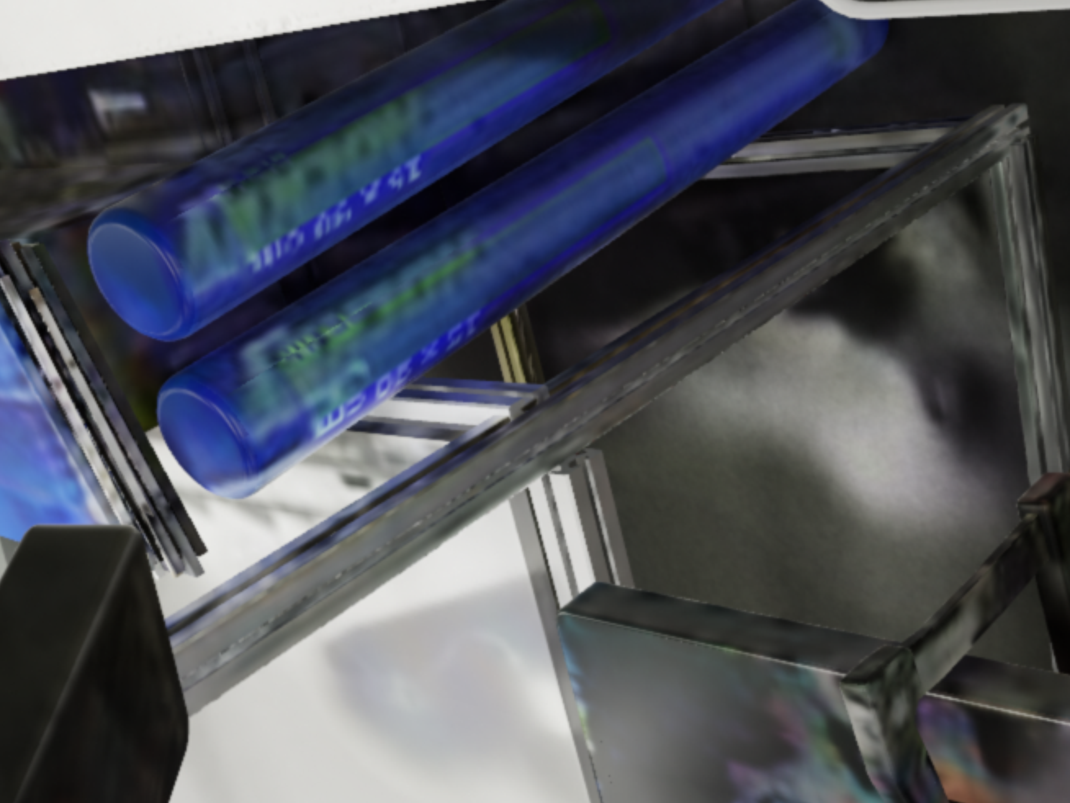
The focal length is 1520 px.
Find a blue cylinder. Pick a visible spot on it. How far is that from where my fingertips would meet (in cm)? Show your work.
Where the fingertips would meet: at (758, 515), depth ≈ 11.9 cm
Blue cylinder: at (246, 197), depth ≈ 94.6 cm
Forward = object depth − fingertip depth = 94.6 − 11.9 = 82.7 cm
Right of the fingertips ≈ -26.5 cm
Down from the fingertips ≈ -14.8 cm
Straight-line distance = √(forward² + right² + down²) = √(82.7² + (-26.5)² + (-14.8)²) = 88.1 cm
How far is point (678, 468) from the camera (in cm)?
202.8
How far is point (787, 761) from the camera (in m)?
0.562
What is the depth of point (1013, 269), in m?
1.550
